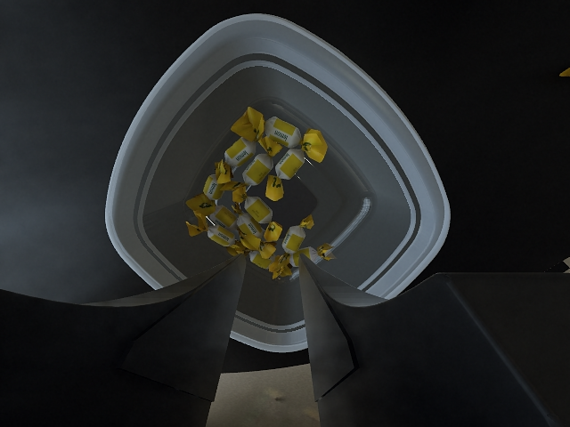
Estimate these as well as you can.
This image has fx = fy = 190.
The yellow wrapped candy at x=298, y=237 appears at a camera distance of 6.3 inches.
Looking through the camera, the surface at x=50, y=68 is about 5.5 inches away.
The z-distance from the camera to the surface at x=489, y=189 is 6.0 inches.
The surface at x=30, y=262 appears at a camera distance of 8.0 inches.
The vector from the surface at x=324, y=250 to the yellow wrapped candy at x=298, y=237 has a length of 1.0 inches.
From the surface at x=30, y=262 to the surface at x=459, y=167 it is 16.5 inches.
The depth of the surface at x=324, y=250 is 6.5 inches.
